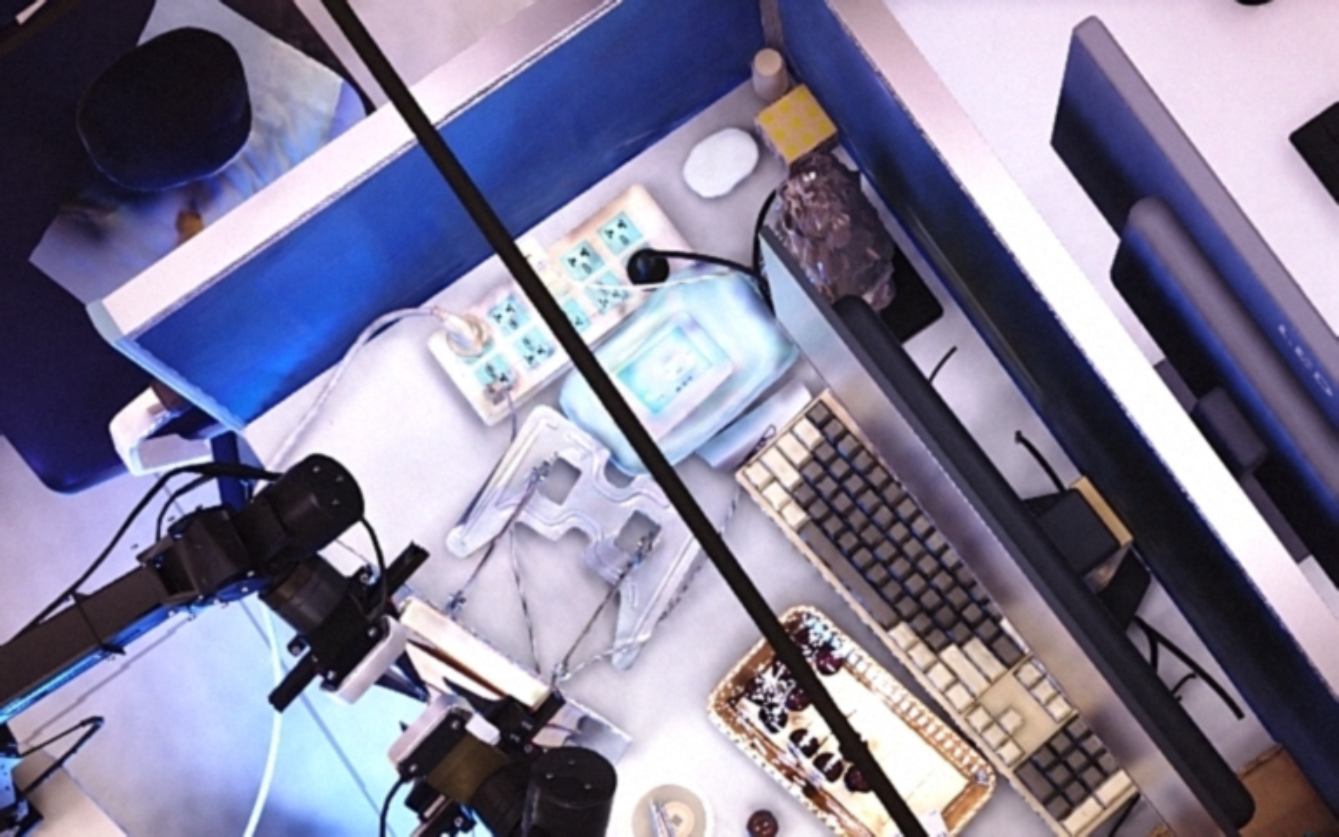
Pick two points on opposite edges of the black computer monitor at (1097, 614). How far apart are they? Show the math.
Actual span ≈ 49.3 cm
Endpoints: (851, 295), (1253, 816)
Apparent span = √((1253 - 851)² + (816 - 295)²) = 658 px
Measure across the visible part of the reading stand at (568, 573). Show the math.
Actual span ≈ 19.9 cm
Endpoints: (469, 504), (651, 632)
Apparent span = √((651 - 469)² + (632 - 504)²) = 223 px
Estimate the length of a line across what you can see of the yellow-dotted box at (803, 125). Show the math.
Actual span ≈ 6.1 cm
Endpoints: (769, 149), (824, 111)
Apparent span = √((824 - 769)² + (149 - 111)²) = 67 px
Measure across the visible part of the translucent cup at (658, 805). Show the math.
Actual span ≈ 7.8 cm
Endpoints: (620, 805), (709, 805)
Apparent span = 709 - 620 = 89 px
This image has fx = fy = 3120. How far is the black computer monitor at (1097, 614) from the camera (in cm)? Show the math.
Depth = focal length × actual span / apparent span = 3120 × 49.3 / 658 = 233.8 cm
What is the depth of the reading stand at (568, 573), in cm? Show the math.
Depth = focal length × actual span / apparent span = 3120 × 19.9 / 223 = 278.4 cm
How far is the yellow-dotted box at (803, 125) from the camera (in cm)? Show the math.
Depth = focal length × actual span / apparent span = 3120 × 6.1 / 67 = 284.1 cm
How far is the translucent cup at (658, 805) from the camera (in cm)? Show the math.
Depth = focal length × actual span / apparent span = 3120 × 7.8 / 89 = 273.4 cm
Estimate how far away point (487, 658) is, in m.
2.533
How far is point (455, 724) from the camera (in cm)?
231.1
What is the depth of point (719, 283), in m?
2.746
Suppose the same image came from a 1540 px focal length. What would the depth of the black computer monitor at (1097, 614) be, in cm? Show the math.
Depth = focal length × actual span / apparent span = 1540 × 49.3 / 658 = 115.4 cm
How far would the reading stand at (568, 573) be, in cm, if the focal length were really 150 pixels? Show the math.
Depth = focal length × actual span / apparent span = 150 × 19.9 / 223 = 13.4 cm
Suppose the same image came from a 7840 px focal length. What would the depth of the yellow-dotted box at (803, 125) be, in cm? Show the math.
Depth = focal length × actual span / apparent span = 7840 × 6.1 / 67 = 713.8 cm
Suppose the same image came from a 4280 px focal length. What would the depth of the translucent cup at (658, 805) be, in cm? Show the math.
Depth = focal length × actual span / apparent span = 4280 × 7.8 / 89 = 375.1 cm
